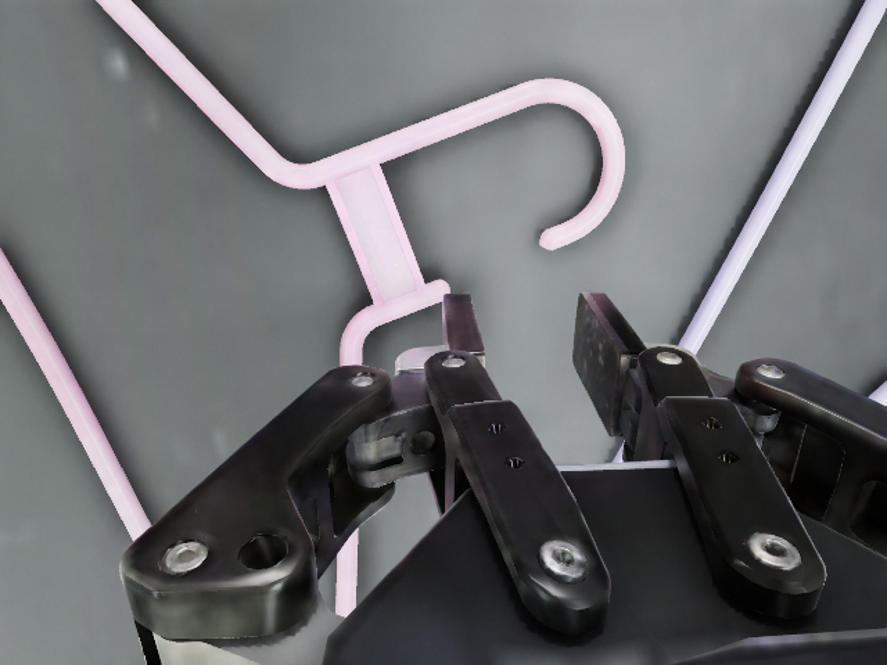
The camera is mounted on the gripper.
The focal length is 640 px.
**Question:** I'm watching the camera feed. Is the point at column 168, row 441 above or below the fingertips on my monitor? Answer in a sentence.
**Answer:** In the photo, the point at column 168, row 441 is below the fingertips.

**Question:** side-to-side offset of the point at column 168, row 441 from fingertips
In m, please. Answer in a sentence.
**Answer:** The sideways correction needed to align the end effector with the point at column 168, row 441 is 0.112 meters to the left.

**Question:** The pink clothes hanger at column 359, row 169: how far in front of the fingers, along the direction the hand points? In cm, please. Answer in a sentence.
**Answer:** Counting only the direction the gripper points, the pink clothes hanger at column 359, row 169 is ahead of the jaw tips by 4.3 centimeters.

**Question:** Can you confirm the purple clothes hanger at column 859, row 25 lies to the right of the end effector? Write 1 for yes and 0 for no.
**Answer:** 1

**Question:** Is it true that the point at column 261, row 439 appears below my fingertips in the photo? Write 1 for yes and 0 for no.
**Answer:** 1.

